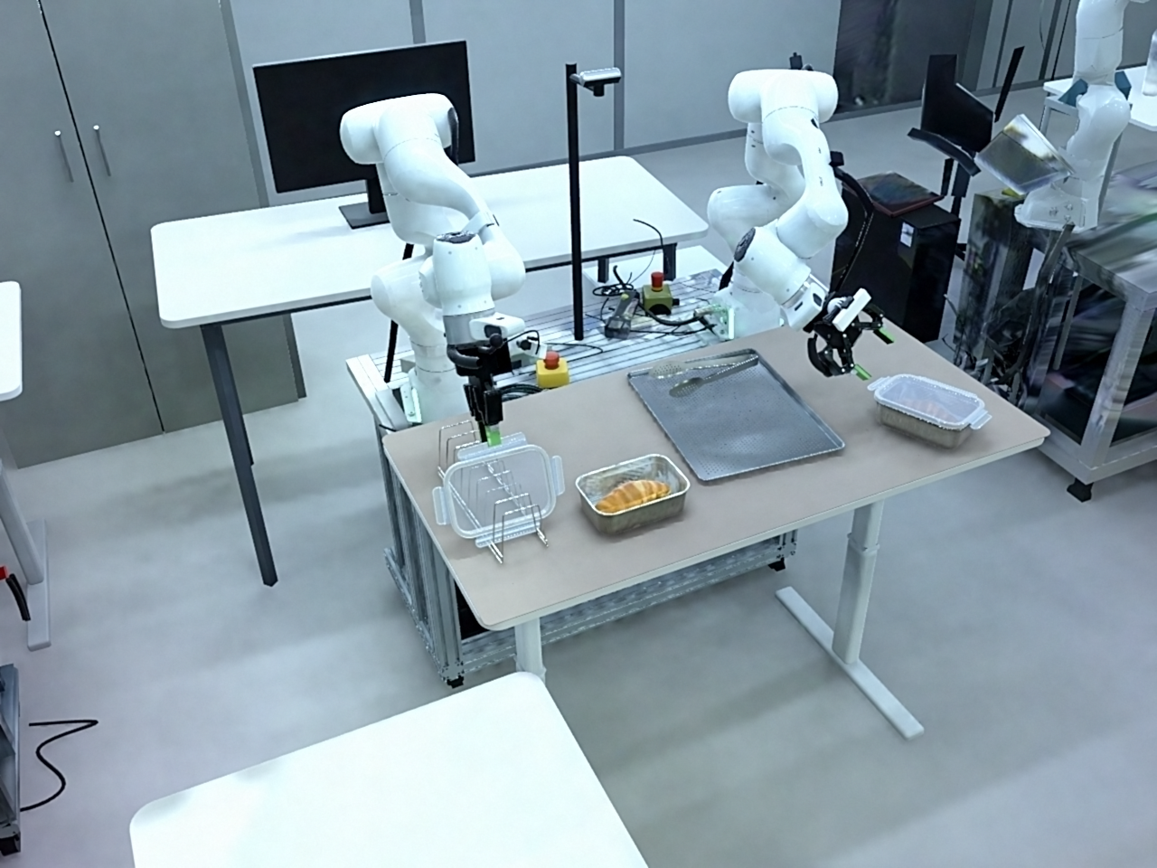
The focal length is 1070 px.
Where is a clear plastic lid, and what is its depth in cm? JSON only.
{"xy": [960, 406], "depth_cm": 209.0}
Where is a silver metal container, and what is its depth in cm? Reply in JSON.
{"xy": [658, 467], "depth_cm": 200.6}
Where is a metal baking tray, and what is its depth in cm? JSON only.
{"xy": [781, 387], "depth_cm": 227.5}
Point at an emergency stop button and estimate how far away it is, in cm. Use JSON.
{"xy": [652, 296], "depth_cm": 281.2}
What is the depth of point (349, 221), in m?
2.959
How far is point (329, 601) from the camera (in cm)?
297.0
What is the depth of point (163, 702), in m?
2.683
